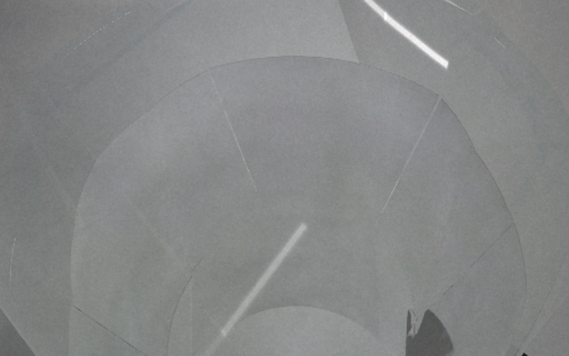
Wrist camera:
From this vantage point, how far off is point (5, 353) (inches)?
7.5
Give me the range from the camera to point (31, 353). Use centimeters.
19.7
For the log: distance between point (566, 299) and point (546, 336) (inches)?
1.3
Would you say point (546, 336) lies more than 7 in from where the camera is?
Yes
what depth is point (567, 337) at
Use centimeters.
36.8
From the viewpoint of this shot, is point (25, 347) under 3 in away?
No
